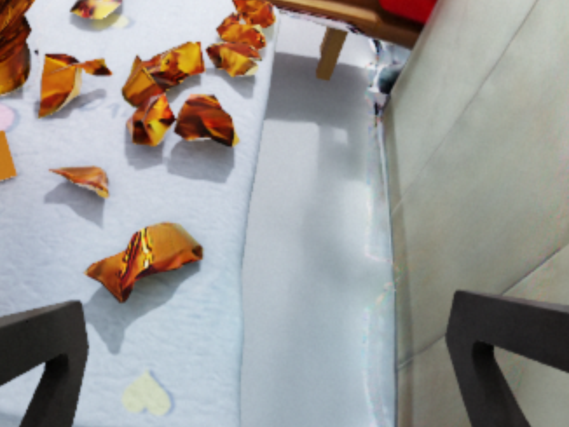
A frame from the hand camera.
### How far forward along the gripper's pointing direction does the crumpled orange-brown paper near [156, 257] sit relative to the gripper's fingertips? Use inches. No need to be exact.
Approximately 12 in

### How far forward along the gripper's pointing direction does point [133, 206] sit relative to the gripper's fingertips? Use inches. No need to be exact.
Approximately 15 in

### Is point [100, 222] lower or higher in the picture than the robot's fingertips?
Higher

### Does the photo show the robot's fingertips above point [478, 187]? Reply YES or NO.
NO

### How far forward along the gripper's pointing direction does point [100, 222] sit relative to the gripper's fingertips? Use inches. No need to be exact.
Approximately 15 in

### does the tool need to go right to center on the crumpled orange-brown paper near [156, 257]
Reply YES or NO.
NO

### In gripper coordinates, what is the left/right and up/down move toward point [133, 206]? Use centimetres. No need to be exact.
Left 12 cm and down 9 cm

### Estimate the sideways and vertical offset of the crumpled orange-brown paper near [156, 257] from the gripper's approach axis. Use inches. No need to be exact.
Left 3 in and down 5 in

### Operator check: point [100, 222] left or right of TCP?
Left

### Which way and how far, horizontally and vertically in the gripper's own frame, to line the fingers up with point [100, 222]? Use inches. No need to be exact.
Left 6 in and down 4 in

